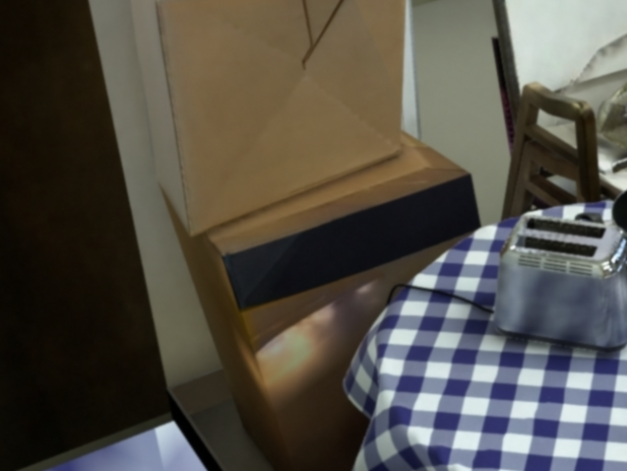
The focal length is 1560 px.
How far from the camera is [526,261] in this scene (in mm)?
2630

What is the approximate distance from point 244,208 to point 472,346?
2.089 ft

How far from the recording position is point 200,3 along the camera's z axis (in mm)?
2874

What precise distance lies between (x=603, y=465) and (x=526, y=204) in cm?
131.7

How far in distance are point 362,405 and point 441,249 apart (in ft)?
1.67

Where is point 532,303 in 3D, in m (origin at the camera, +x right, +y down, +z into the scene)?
(0.378, 0.118, 2.669)

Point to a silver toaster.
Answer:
[562, 305]

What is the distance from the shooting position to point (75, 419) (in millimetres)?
3732

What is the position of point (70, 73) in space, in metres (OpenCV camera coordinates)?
(-0.511, -0.341, 3.309)

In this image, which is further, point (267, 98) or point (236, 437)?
point (236, 437)

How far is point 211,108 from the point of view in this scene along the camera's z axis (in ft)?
9.82

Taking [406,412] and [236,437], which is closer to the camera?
[406,412]

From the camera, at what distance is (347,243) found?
3173 millimetres

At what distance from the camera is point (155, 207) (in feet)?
11.54

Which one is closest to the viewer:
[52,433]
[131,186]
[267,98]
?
[267,98]

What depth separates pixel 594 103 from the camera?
381.9 cm

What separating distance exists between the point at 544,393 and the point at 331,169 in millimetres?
811

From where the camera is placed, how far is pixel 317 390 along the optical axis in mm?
3333
